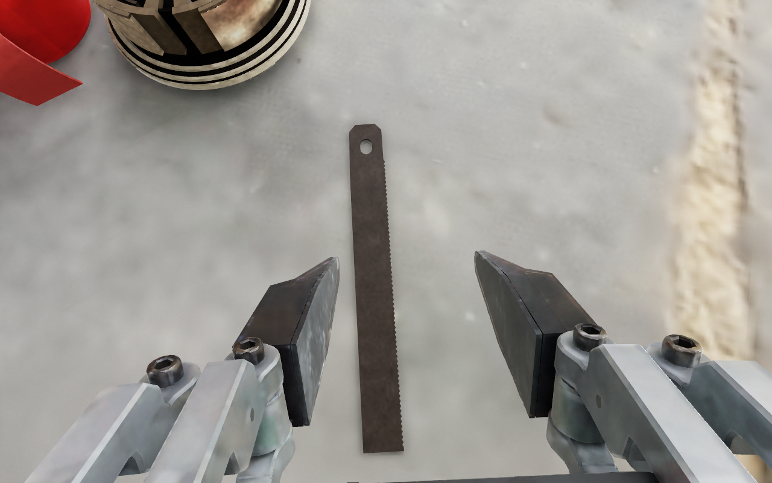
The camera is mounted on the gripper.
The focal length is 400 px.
L/R offset from the gripper to the surface at [223, 61] - left 12 cm
the surface at [223, 61] axial distance ahead of gripper - 17 cm
fingertip plane to the surface at [29, 96] - 16 cm
fingertip aim correction toward the surface at [191, 47] - left 14 cm, then up 8 cm
